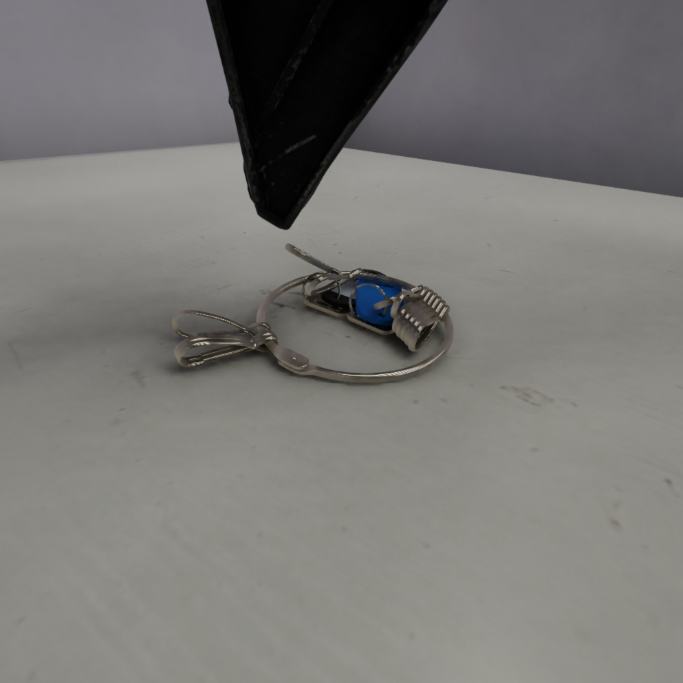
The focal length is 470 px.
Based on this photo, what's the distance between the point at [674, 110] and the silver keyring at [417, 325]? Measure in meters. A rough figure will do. Best guess: 0.58 metres.
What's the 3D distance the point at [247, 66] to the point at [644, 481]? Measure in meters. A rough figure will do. About 0.16 metres.
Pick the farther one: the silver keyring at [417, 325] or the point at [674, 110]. The point at [674, 110] is deeper.
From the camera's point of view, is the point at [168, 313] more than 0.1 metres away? yes
